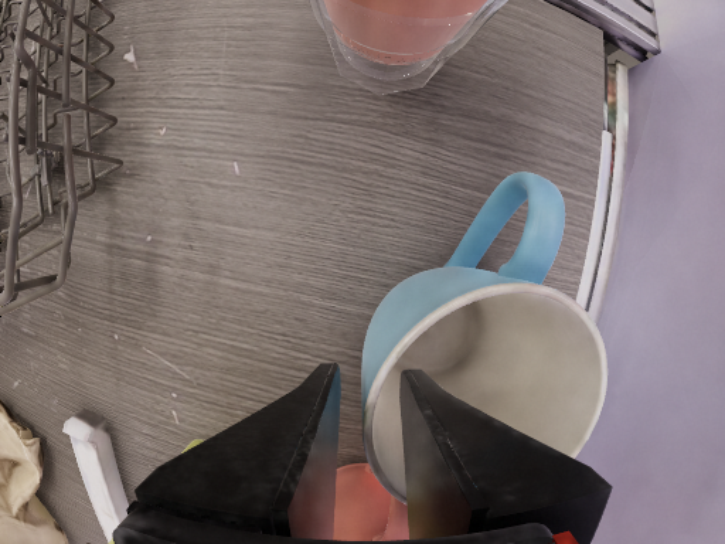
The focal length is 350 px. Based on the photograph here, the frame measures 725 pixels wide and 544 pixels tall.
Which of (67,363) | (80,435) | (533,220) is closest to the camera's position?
(533,220)

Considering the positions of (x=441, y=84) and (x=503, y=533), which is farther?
(x=441, y=84)

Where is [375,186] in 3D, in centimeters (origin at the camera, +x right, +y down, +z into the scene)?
(0.7, -4.6, 18.4)

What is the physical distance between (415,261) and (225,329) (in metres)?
0.116

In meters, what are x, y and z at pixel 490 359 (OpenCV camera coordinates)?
(0.068, 0.046, 0.173)

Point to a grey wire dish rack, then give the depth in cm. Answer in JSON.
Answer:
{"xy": [12, 126], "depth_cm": 7.7}

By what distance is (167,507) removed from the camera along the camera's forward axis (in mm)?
36

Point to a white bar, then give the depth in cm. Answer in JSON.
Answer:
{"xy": [85, 421], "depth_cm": 18.3}

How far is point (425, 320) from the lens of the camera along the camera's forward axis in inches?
3.44

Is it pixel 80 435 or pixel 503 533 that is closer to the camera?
pixel 503 533

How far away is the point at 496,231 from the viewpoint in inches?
5.63

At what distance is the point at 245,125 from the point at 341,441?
19.9 cm

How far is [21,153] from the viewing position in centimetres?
16.9

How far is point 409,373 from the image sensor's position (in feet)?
0.350

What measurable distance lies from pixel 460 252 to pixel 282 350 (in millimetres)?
113

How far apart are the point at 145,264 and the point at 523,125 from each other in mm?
245

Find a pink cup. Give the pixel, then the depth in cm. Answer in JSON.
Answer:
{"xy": [404, 41], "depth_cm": 10.3}

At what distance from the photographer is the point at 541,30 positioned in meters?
0.173

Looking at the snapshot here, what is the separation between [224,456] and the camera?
0.050 metres

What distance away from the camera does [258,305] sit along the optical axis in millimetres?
191
